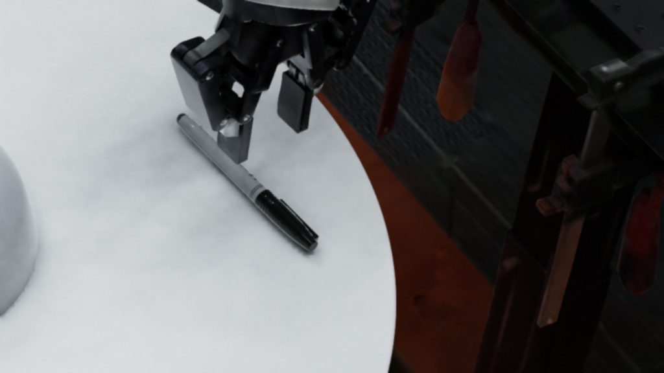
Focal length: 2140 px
Give the depth of point <161, 248> relative to the camera.
A: 209 cm
B: 132 cm
-> B
please estimate depth for point <408, 46>
A: 162 cm
B: 247 cm
-> A
Distance from camera to point <535, 294>: does it exceed 80 cm?
A: No
B: Yes
-> B
Depth-wise, which is further back, point <303, 282> or point <385, 144>?
A: point <303, 282>
B: point <385, 144>
-> B
